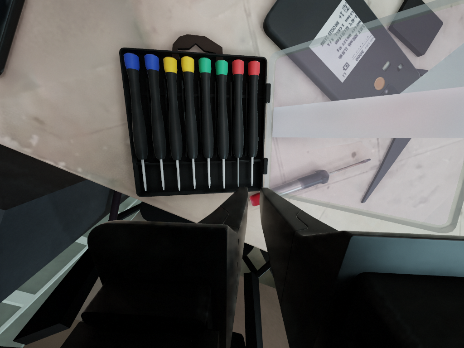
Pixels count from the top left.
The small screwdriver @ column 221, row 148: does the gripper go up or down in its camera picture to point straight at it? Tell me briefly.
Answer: Up in the wrist-cam view.
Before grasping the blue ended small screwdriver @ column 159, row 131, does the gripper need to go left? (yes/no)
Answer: Yes.
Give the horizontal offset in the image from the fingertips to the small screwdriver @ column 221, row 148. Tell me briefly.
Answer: 25 millimeters left, approximately.
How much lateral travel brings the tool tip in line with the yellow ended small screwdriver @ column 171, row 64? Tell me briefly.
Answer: About 64 millimeters left.
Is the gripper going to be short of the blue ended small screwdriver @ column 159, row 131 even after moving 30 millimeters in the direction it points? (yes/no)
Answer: Yes.
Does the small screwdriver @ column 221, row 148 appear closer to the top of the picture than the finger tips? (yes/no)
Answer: Yes.
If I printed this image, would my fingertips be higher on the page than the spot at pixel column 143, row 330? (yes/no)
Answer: Yes.
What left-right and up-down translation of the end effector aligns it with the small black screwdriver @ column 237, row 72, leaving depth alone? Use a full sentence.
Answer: Move 12 millimeters left and 76 millimeters up to align with the small black screwdriver @ column 237, row 72.
